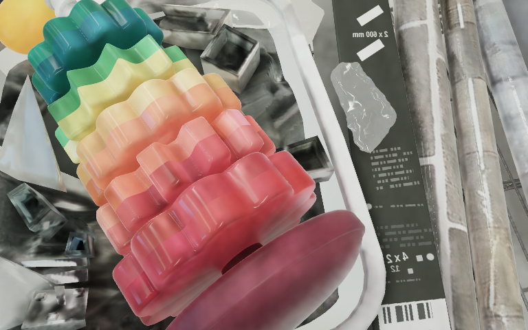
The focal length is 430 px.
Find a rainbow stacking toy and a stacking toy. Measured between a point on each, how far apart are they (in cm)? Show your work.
Rainbow stacking toy: at (157, 277), depth ≈ 22.3 cm
Stacking toy: at (278, 291), depth ≈ 21.3 cm
Difference in the image plane ≈ 6.3 cm
Depth difference = 22.3 - 21.3 = 1.0 cm
Total distance = sqrt(difference in the image plane^2 + depth difference^2) = sqrt(6.3^2 + 1.0^2) = 6.4 cm
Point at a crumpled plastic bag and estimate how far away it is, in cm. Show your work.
Location: (367, 130)
Edges: (345, 114), (379, 90)
Size in the image = sqrt((379 - 345)^2 + (114 - 90)^2) = 42 px
Real size ≈ 3.6 cm
Depth = focal length * real size / size in the image = 430 * 3.6 / 42 = 36.9 cm
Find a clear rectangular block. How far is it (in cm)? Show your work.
Location: (43, 220)
Edges: (12, 189), (56, 232)
Size in the image = sqrt((56 - 12)^2 + (232 - 189)^2) = 62 px
Real size ≈ 4.6 cm
Depth = focal length * real size / size in the image = 430 * 4.6 / 62 = 31.9 cm
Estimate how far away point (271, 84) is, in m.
0.40
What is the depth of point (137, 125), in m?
0.25
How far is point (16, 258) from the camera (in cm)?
33.3
